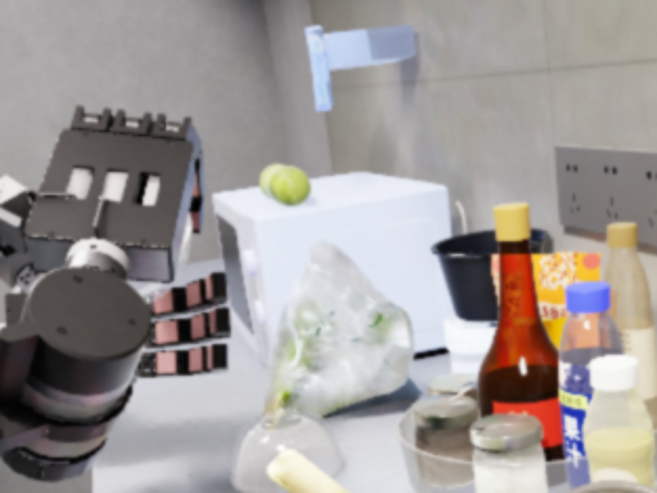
**What is the distance between the camera and the point at x=385, y=185?
[a] 2.99 m
[b] 0.41 m
[c] 1.55 m
[d] 0.80 m**
[c]

**between the point at x=307, y=405 and the point at x=223, y=296 which is further from camera
[a] the point at x=307, y=405
[b] the point at x=223, y=296**
[a]

**Identify the one closer to the camera: the point at x=467, y=280 or the point at x=359, y=242.
[a] the point at x=359, y=242
[b] the point at x=467, y=280**
[b]

**If you measured straight from the point at x=34, y=244 to the point at x=359, y=242 with a ruler, what would you get?
[a] 1.55 m
[b] 0.48 m
[c] 0.71 m
[d] 1.05 m**
[c]

